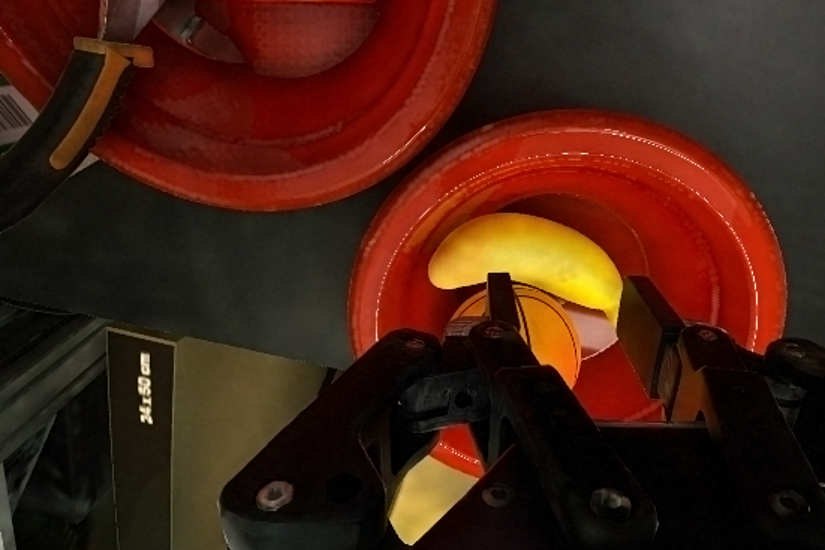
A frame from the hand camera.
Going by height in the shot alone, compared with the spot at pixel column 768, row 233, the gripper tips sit lower.
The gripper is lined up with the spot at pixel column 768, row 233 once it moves 7.7cm right and 1.3cm up.
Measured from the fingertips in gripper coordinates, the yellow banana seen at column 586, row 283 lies 2.0cm right, 1.8cm down and 4.9cm forward.
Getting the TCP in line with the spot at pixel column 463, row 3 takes 3.1cm left and 8.4cm up.
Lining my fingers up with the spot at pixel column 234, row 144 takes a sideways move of 11.6cm left.
